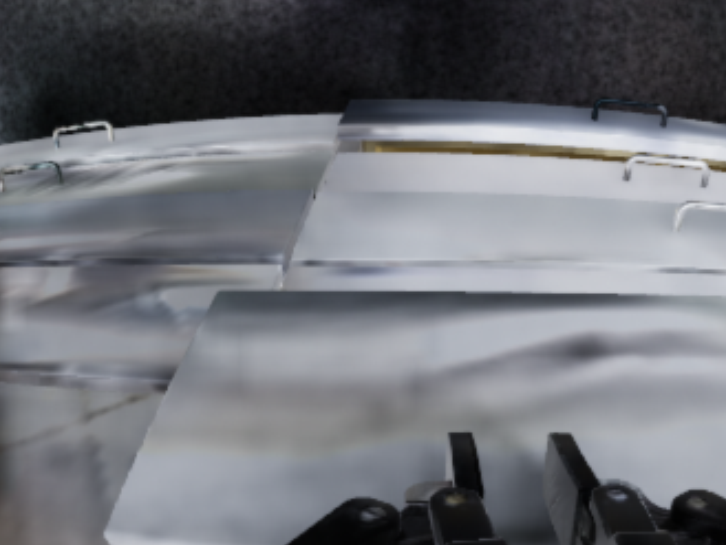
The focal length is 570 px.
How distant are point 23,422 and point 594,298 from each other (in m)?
0.32

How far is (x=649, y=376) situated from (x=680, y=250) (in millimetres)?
280

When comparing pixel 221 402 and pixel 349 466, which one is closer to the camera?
pixel 349 466

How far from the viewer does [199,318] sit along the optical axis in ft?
1.21

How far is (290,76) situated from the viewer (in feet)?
2.89

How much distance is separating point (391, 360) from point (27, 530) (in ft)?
0.65

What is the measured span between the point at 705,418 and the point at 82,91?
1.03 m

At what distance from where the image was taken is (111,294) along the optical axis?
0.40 m

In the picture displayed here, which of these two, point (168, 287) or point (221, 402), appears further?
point (168, 287)

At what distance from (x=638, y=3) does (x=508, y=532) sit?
88.7 centimetres

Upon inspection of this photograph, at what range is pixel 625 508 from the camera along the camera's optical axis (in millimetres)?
105

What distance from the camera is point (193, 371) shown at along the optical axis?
0.22 metres

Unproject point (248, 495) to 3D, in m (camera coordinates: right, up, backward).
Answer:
(-0.037, -0.068, -0.165)

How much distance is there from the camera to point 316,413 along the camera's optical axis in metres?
0.20

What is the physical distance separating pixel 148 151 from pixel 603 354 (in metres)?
0.64

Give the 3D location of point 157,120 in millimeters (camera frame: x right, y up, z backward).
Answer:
(-359, 265, -929)

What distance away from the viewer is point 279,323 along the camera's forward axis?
0.25m

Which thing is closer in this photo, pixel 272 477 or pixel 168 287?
pixel 272 477

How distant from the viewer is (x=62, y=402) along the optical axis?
0.31m

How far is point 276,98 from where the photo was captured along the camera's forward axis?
90.0 cm

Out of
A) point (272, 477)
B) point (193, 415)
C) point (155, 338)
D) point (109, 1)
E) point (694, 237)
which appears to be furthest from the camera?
point (109, 1)

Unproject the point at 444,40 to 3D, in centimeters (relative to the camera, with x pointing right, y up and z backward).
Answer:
(11.9, 36.2, -83.3)

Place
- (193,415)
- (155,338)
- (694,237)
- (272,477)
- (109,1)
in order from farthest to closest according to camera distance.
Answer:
(109,1) → (694,237) → (155,338) → (193,415) → (272,477)
